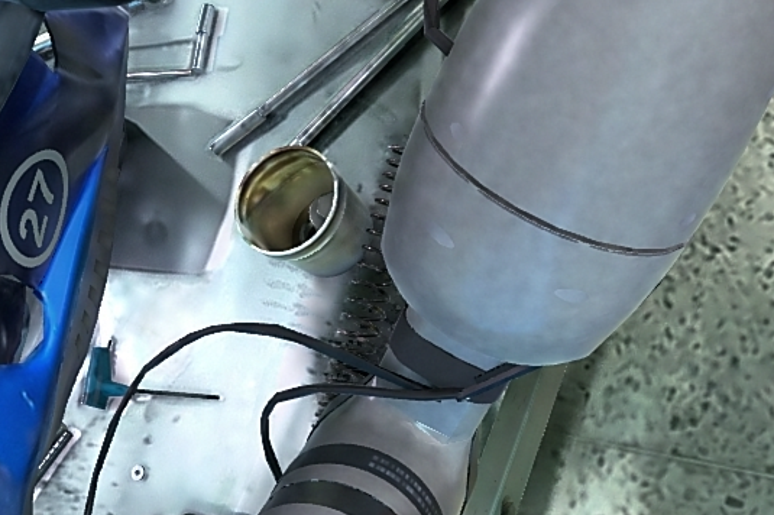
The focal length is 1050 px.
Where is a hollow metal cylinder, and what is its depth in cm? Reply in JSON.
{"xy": [277, 190], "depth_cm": 88.4}
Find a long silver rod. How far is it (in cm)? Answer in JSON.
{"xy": [411, 25], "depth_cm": 90.4}
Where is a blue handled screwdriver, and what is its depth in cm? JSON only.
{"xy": [101, 392], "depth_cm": 94.7}
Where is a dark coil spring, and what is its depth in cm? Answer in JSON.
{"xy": [373, 349], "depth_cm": 82.9}
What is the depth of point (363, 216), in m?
0.862
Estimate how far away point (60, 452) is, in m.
0.967
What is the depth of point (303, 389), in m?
0.581
